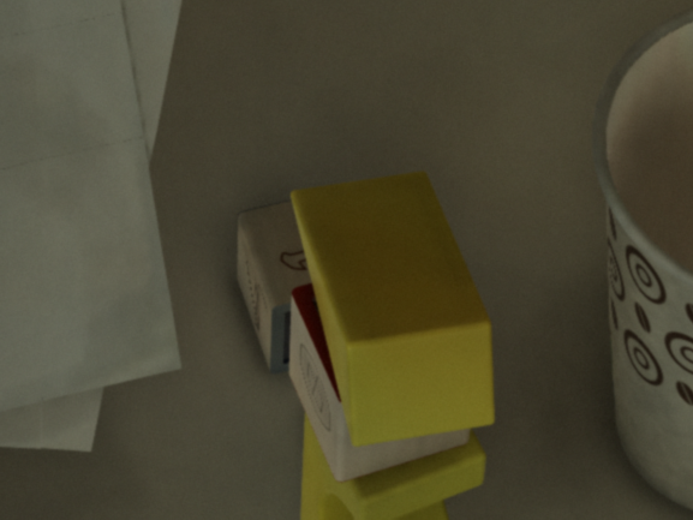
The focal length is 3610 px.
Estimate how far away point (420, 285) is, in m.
0.718
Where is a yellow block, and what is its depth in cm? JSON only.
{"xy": [411, 280], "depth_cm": 72.0}
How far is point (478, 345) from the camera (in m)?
0.708
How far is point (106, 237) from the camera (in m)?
0.812
